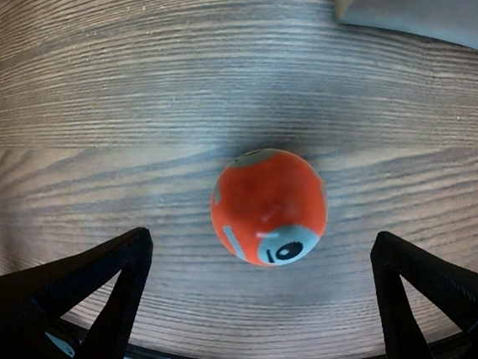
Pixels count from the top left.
Query: How wide should I open the fingers to get around the red ball? Answer in inches.
Result: Approximately 2 inches
